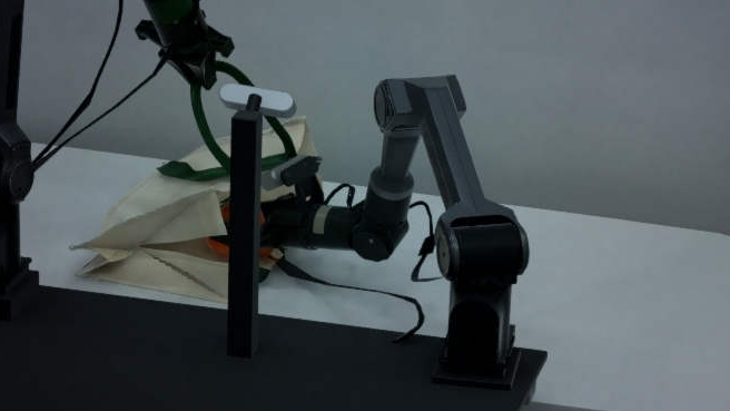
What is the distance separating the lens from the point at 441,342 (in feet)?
13.295

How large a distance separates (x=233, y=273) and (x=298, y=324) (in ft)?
0.542

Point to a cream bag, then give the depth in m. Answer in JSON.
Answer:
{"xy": [138, 228], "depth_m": 4.377}

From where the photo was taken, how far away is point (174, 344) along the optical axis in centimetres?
402.0

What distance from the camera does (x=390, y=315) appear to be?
170.31 inches

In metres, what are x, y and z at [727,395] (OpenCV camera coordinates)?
(0.440, 0.231, 4.127)

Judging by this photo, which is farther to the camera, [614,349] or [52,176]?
[52,176]

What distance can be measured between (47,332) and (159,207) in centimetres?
35.3

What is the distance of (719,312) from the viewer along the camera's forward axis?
4371 millimetres

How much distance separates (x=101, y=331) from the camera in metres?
4.051

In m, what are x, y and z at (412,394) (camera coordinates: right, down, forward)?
(0.054, 0.218, 3.908)

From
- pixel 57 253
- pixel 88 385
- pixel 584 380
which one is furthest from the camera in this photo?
pixel 57 253

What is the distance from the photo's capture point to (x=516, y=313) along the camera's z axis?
4346 millimetres

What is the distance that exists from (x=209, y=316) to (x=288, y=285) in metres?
0.320

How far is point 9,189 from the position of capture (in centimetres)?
403.8

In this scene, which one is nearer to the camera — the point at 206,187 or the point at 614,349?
the point at 614,349

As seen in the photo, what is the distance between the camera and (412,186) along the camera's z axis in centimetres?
427.0

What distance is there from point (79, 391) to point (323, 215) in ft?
1.896
